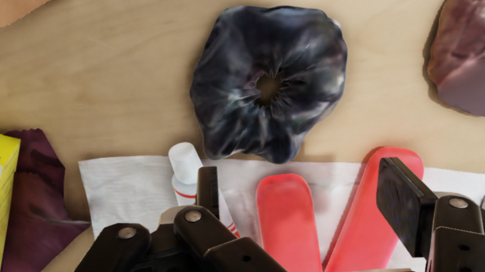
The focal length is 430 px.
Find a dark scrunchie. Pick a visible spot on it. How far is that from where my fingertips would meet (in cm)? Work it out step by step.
Where the fingertips would meet: pixel (296, 177), depth ~ 17.4 cm
Dark scrunchie: pixel (307, 51), depth ~ 22.8 cm
Forward = object depth - fingertip depth = 22.8 - 17.4 = 5.4 cm
Right of the fingertips ~ 1.4 cm
Down from the fingertips ~ -6.4 cm
Straight-line distance = sqrt(forward**2 + right**2 + down**2) = sqrt(5.4**2 + 1.4**2 + (-6.4)**2) = 8.5 cm
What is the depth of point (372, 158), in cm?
27.3
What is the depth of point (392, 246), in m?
0.298
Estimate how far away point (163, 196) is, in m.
0.289
